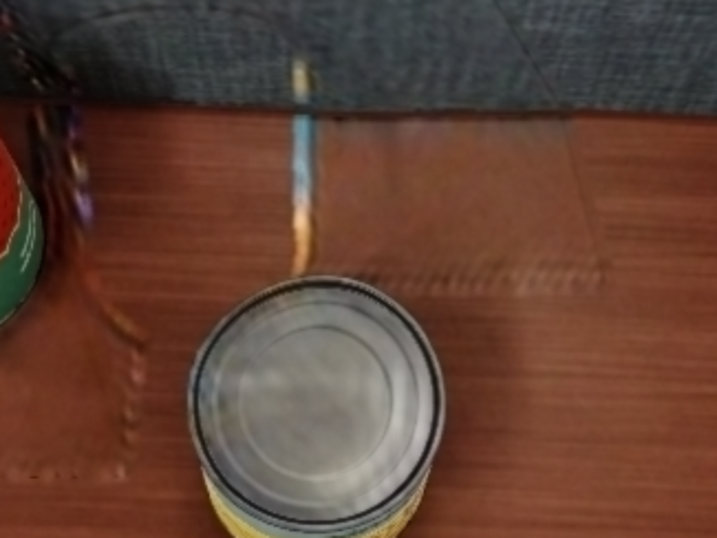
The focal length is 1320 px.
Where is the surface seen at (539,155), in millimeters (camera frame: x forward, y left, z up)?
(409, -56, 35)

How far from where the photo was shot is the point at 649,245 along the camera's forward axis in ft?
1.31

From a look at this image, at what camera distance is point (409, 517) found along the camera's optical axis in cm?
35.7

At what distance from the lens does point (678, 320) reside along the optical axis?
389 mm

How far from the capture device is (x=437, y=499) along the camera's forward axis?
14.46 inches

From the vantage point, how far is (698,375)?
383 millimetres

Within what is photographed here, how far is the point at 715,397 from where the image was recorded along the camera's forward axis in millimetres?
381

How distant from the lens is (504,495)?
368mm

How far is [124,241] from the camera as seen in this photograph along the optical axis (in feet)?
1.30

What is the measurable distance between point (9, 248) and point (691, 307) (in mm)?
198

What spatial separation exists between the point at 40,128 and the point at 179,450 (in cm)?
11.3

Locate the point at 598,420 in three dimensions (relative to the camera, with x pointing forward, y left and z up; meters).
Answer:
(0.377, -0.069, -0.044)

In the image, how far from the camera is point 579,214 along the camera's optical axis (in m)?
0.40

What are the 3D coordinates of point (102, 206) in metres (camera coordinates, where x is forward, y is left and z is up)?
(0.399, 0.078, 0.019)
